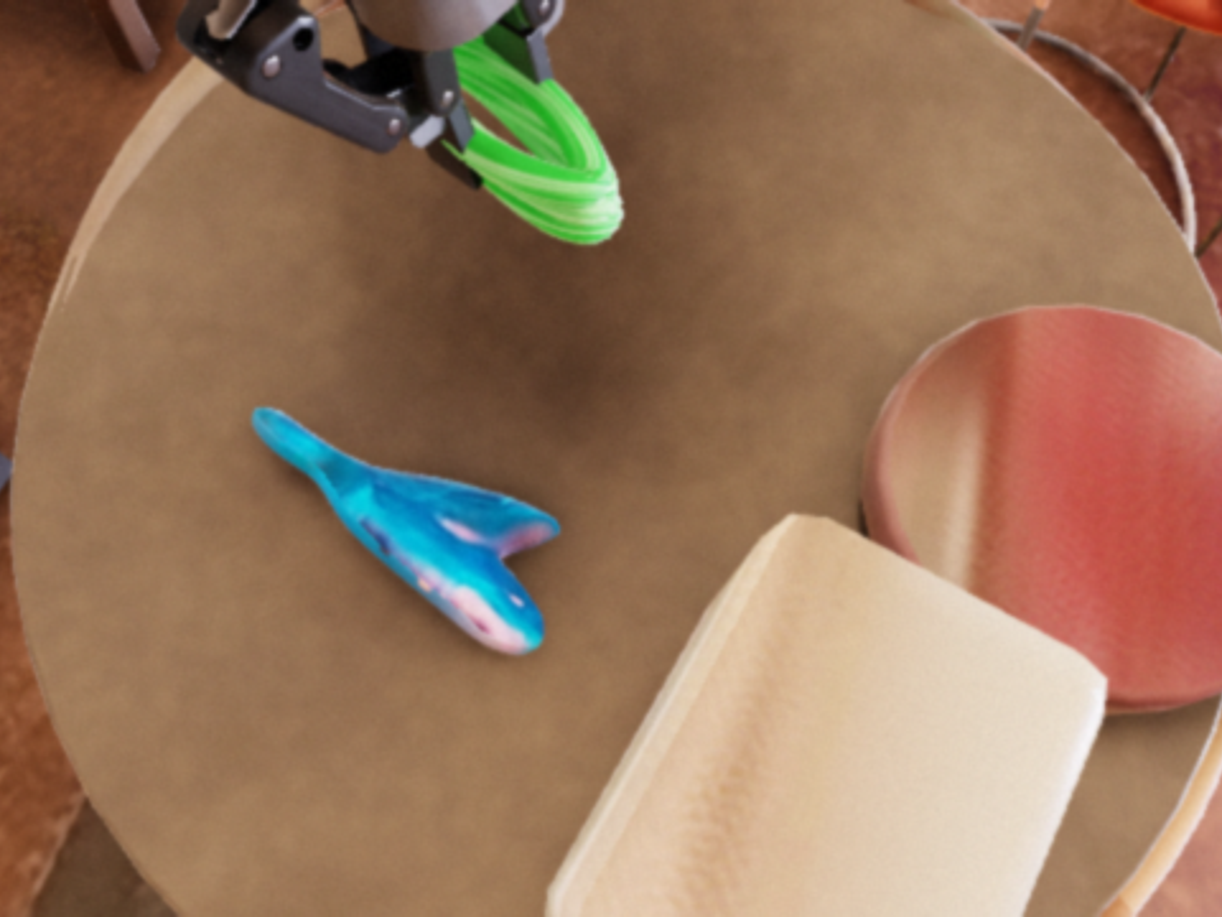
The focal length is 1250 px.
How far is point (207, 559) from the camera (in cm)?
44.3
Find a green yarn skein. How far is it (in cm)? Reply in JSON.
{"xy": [571, 151], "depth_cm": 36.8}
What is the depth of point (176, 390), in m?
0.464
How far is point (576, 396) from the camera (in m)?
0.477
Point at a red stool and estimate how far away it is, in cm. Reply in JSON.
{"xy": [1220, 16], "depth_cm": 67.9}
